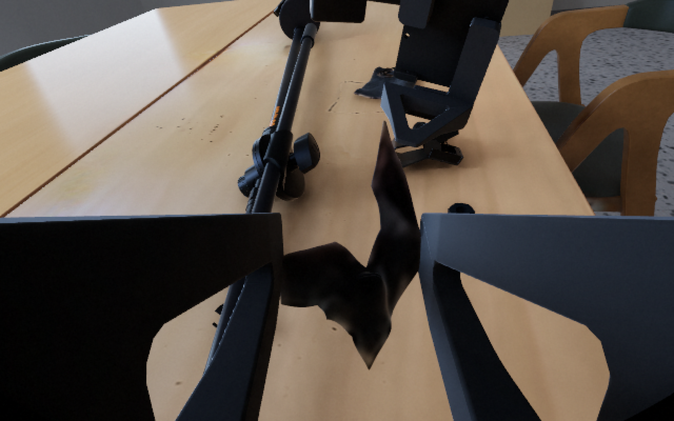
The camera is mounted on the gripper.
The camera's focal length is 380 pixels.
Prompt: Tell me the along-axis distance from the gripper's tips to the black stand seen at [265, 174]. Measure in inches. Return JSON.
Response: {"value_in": 9.1}

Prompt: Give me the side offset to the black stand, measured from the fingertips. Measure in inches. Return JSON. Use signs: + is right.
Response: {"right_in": -2.6}

